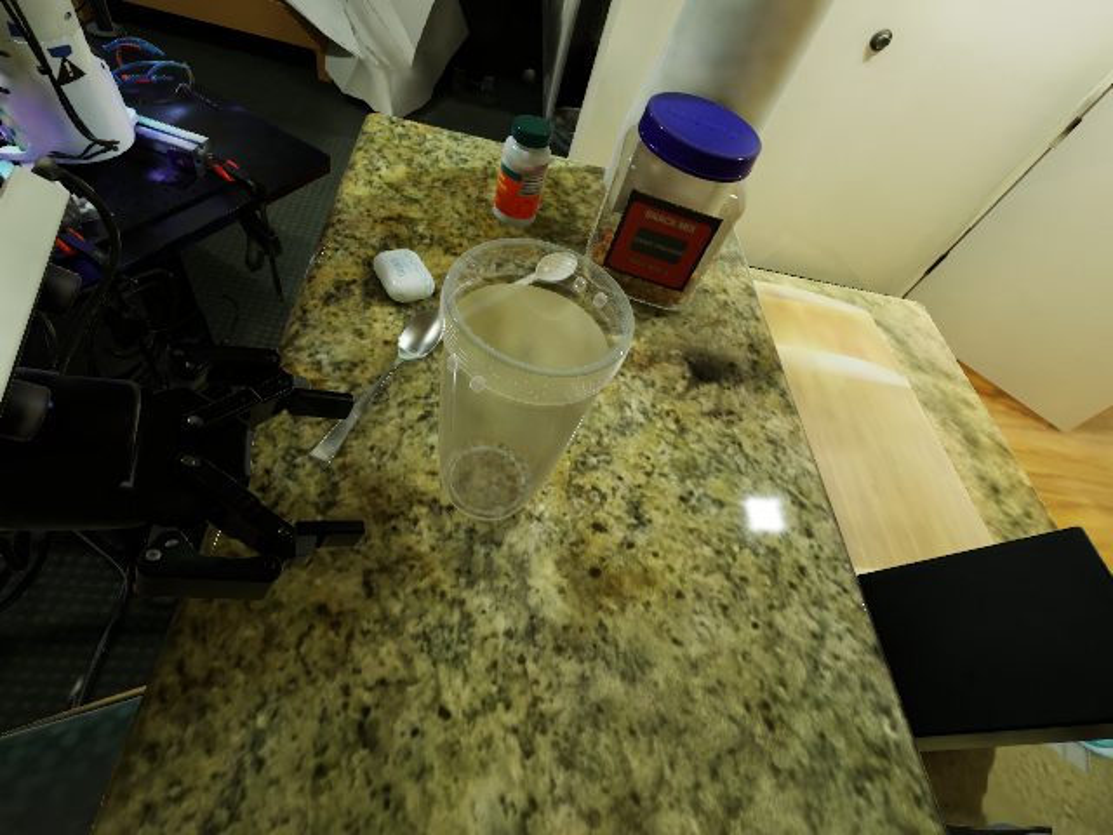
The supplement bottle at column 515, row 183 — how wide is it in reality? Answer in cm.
Around 4.9 cm
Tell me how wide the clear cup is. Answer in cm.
Around 9.3 cm
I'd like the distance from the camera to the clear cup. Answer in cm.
Around 26.1 cm
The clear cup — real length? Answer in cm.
Around 15.7 cm
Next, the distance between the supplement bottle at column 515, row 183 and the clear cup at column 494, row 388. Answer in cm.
Around 39.9 cm
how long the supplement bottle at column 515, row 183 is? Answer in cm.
Around 8.5 cm
